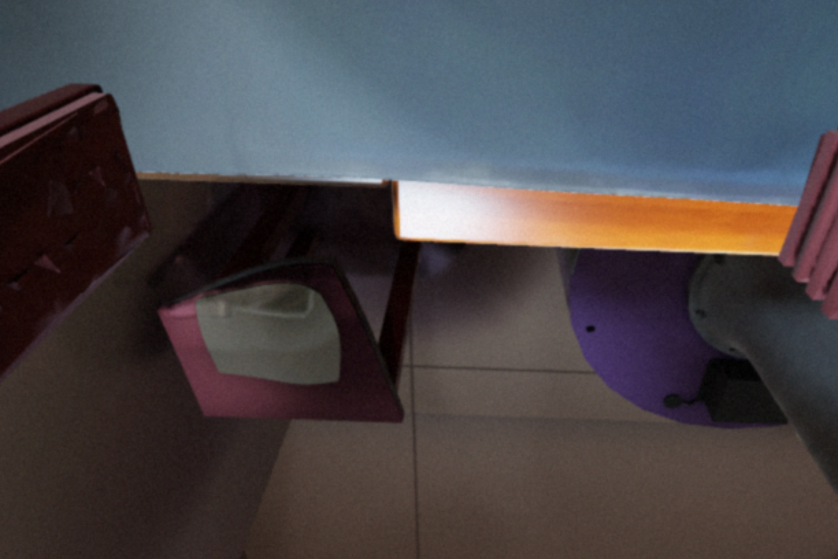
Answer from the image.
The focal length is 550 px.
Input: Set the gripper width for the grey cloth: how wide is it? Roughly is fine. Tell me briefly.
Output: Around 16 cm, I'd say.
